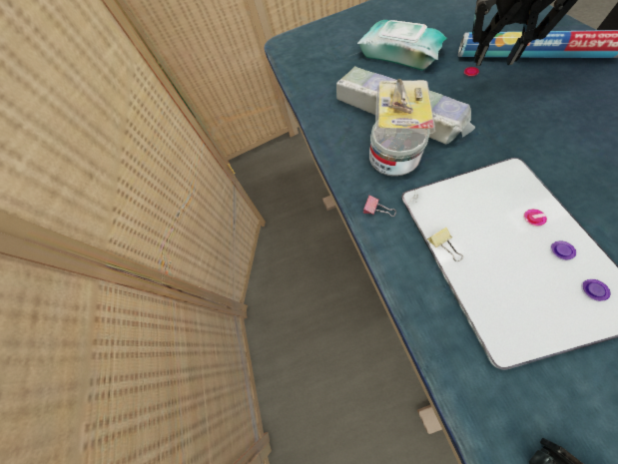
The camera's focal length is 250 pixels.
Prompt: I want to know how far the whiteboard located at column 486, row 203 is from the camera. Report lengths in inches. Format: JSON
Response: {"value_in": 16.7}

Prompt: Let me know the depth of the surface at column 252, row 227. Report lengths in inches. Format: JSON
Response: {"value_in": 47.4}

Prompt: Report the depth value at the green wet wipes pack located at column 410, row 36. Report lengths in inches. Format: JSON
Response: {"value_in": 22.6}

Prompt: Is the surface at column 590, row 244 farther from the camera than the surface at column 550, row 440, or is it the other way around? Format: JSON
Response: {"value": "surface at column 590, row 244"}

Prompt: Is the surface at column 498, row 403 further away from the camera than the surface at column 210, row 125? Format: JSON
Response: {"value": false}

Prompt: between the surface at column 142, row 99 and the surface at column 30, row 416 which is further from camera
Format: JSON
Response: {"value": "surface at column 142, row 99"}

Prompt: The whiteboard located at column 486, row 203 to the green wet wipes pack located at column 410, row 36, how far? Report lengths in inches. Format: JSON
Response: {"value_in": 17.1}

